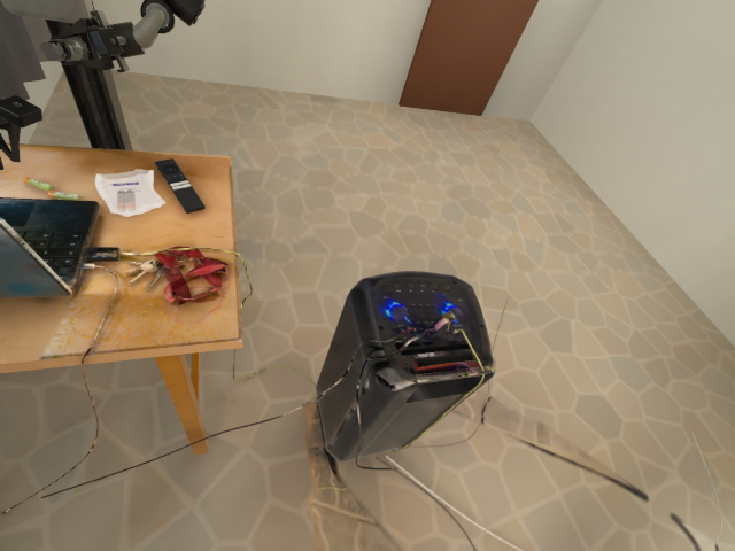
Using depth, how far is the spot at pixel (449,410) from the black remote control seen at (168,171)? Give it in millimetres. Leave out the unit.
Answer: 874
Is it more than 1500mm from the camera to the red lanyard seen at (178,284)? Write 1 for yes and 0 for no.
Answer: 0
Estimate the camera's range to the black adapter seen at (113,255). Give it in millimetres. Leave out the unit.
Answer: 640
